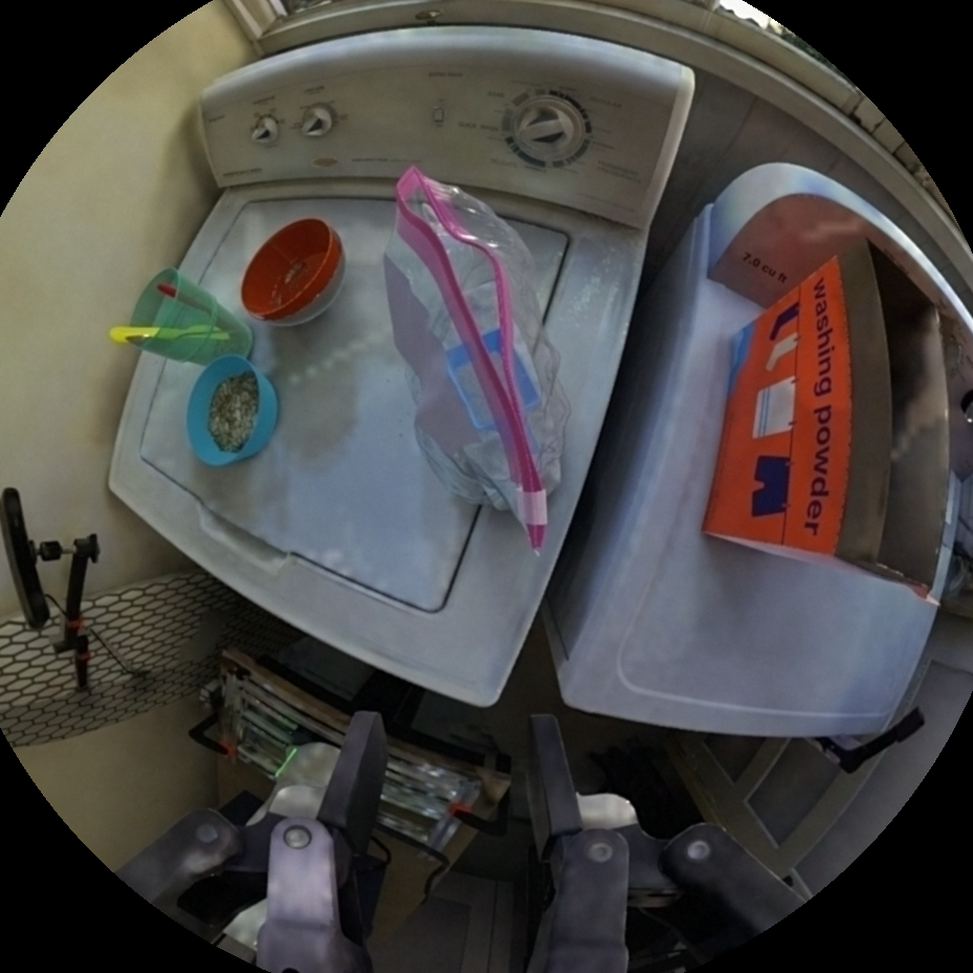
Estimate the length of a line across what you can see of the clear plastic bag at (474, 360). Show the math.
Real size ~ 9.2 cm
Opposite edges: (405, 377), (551, 343)
Size in the image = sqrt((551 - 405)**2 + (377 - 343)**2) = 150 px
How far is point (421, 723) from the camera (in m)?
1.249
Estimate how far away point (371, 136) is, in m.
0.303
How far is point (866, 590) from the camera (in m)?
0.295
